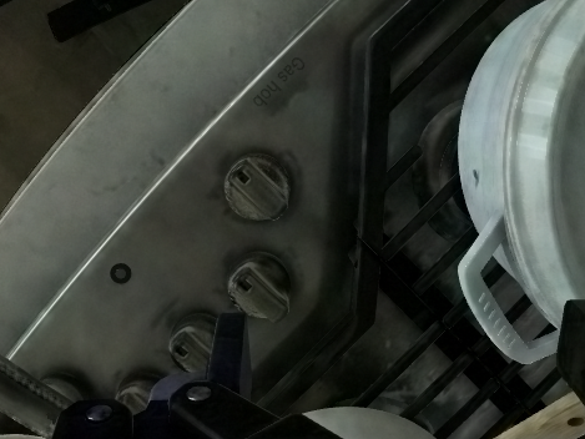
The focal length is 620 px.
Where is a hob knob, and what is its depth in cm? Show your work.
Position in the image: (246, 286)
Edges: (258, 250), (258, 317)
Apparent size = 317 − 250 = 67 px
True size ≈ 4.7 cm
Depth = focal length × true size / apparent size = 620 × 4.7 / 67 = 43.5 cm
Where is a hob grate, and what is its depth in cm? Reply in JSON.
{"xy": [377, 135], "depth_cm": 38.3}
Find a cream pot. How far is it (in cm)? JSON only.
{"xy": [33, 404], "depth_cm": 28.1}
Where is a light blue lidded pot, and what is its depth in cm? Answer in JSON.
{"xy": [487, 137], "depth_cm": 31.5}
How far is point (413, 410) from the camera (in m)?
0.45
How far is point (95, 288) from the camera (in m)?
0.43
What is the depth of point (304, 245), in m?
0.44
